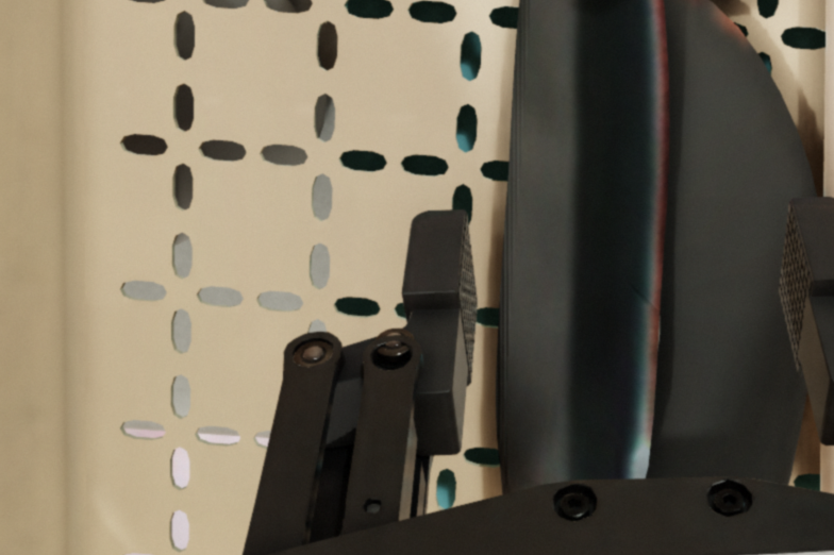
- teleop check: sideways distance from claw to the spot at pixel column 570, row 199 (cm)?
- left: 0.7 centimetres
- sideways offset the spot at pixel column 110, row 18 vs gripper
A: left: 10.7 centimetres
B: right: 10.7 centimetres
- A: left: 10.7 centimetres
